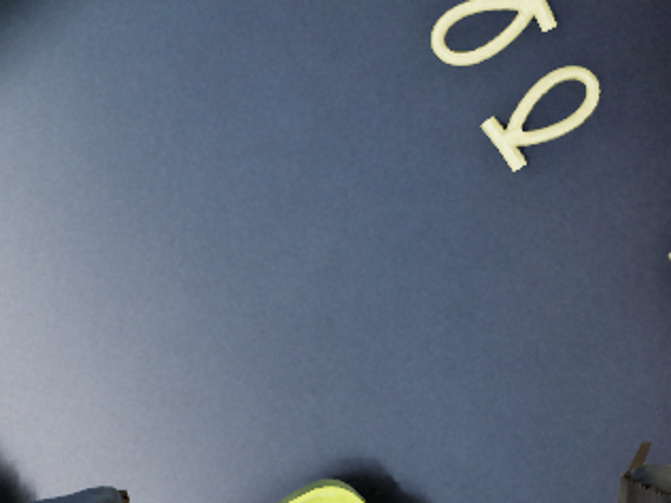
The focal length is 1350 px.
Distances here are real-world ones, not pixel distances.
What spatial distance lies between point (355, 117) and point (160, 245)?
0.182ft

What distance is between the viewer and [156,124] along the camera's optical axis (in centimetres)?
32.3

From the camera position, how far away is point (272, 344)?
323 millimetres

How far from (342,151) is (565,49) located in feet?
0.19

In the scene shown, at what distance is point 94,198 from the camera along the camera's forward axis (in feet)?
1.06

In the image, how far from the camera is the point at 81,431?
322mm

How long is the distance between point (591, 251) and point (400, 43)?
6.8 cm

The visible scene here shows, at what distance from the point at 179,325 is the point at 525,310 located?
83 mm

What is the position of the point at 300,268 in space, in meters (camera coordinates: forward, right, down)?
(0.324, -0.008, 0.004)

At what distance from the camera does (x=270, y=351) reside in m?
0.32

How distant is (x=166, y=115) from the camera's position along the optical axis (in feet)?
1.06

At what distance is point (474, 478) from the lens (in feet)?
1.06

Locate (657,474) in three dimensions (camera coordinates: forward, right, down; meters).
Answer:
(0.088, 0.021, 0.015)

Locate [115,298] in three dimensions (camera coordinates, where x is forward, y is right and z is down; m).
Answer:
(0.322, -0.052, 0.011)

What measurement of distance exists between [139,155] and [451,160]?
0.07 metres

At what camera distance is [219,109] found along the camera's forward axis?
323 millimetres

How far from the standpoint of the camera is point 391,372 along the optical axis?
32.4cm
